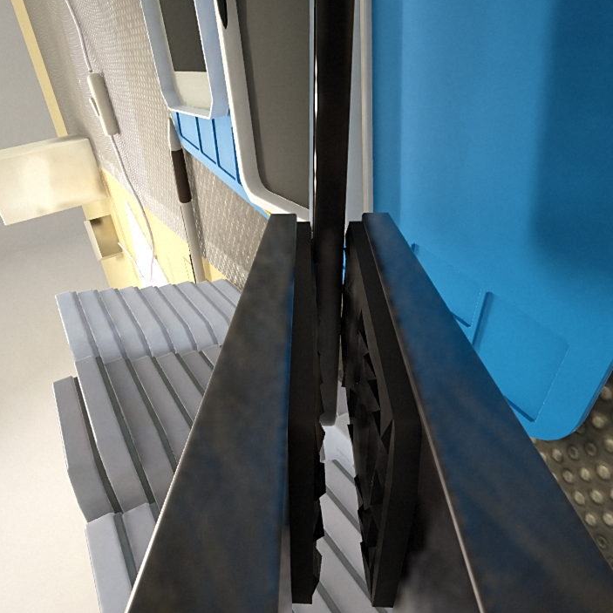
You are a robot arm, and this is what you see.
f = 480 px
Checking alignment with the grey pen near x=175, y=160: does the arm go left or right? To grasp the grey pen near x=175, y=160, the jaws have to slide left.
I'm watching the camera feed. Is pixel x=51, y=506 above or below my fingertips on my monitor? In the picture, pixel x=51, y=506 is below the fingertips.
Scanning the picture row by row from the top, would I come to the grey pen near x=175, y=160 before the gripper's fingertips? Yes.
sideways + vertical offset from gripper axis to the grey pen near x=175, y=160 To line the gripper up with the grey pen near x=175, y=160 in its own frame, it should move 9.6 cm left and 4.8 cm down.
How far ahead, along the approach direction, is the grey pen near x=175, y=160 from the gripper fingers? In the pointing direction, the distance still to close between the jaws and the grey pen near x=175, y=160 is 28.3 cm.
